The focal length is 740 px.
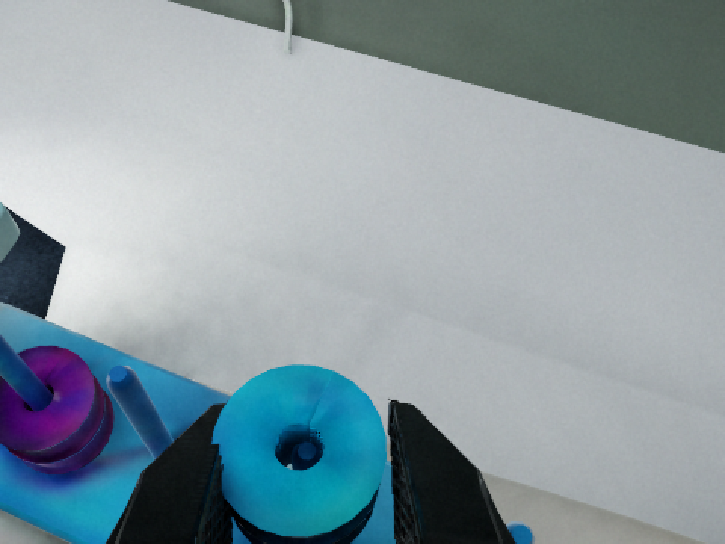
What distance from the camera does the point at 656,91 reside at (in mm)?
528

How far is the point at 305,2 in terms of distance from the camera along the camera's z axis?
0.557 metres

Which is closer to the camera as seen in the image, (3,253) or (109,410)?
(109,410)

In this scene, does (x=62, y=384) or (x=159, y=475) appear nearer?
(x=159, y=475)

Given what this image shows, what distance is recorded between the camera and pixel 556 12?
56.4 centimetres

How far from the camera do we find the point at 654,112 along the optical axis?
0.518 meters

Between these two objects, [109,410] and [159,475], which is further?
[109,410]

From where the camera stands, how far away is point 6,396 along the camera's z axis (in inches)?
5.26

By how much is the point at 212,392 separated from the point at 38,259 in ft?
1.027

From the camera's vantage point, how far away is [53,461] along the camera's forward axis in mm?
136

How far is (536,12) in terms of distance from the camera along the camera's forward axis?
563 mm

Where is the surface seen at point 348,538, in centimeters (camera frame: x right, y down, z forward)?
(-0.2, 3.5, 9.7)

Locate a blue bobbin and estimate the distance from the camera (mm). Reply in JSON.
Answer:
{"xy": [265, 485], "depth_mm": 84}

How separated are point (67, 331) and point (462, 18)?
46.6cm

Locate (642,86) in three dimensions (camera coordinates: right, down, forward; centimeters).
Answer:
(19.4, -12.9, 52.9)

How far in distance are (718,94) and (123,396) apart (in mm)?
530

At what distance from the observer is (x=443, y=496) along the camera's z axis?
2.99 inches
